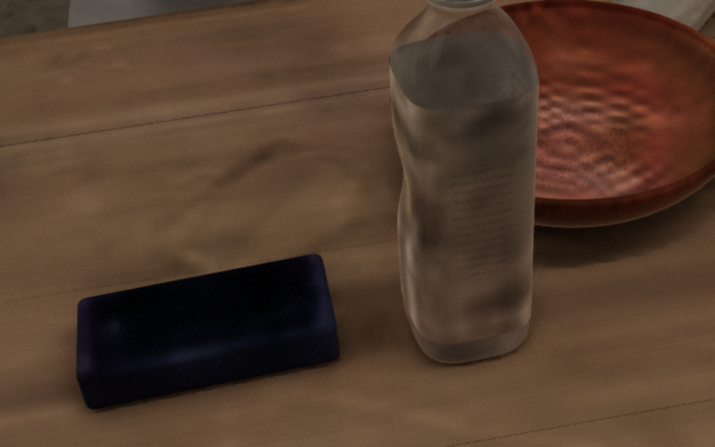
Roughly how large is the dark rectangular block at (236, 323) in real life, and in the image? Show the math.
Real size ≈ 13.3 cm
Opposite edges: (76, 356), (332, 304)
Size in pixels = √((332 - 76)² + (356 - 304)²) = 261 px
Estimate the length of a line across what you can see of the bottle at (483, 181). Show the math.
Real size ≈ 6.1 cm
Opposite edges: (403, 181), (535, 181)
Size in pixels = 535 - 403 = 132 px
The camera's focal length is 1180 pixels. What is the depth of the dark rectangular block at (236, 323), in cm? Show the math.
Depth = focal length × real size / size in pixels = 1180 × 13.3 / 261 = 60.1 cm
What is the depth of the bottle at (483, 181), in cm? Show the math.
Depth = focal length × real size / size in pixels = 1180 × 6.1 / 132 = 54.5 cm
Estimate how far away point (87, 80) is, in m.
0.85
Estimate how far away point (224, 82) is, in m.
0.83
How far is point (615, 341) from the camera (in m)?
0.61
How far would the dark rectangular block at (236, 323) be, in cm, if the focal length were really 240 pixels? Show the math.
Depth = focal length × real size / size in pixels = 240 × 13.3 / 261 = 12.2 cm
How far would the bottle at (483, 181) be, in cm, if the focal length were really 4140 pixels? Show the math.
Depth = focal length × real size / size in pixels = 4140 × 6.1 / 132 = 191.3 cm
